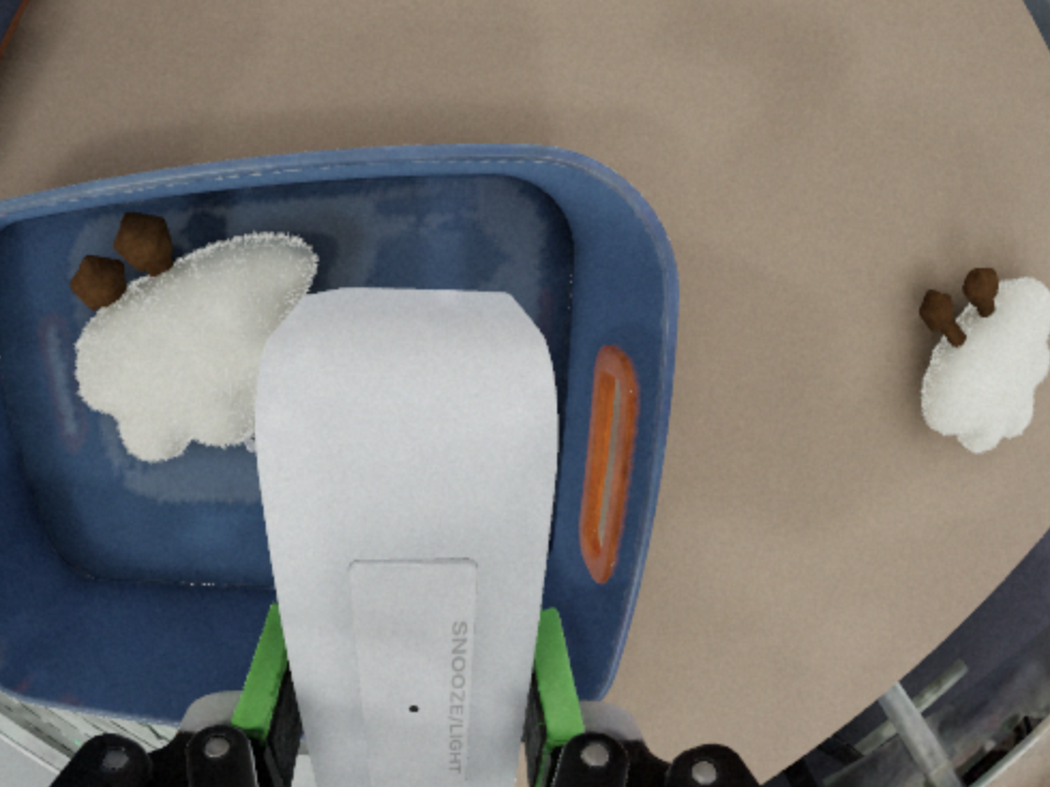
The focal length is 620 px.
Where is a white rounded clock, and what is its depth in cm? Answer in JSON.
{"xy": [463, 423], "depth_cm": 9.0}
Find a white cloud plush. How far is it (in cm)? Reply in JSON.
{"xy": [980, 384], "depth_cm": 21.2}
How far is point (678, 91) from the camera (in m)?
0.203
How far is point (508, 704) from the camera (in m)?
0.113
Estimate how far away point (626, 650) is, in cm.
32.0
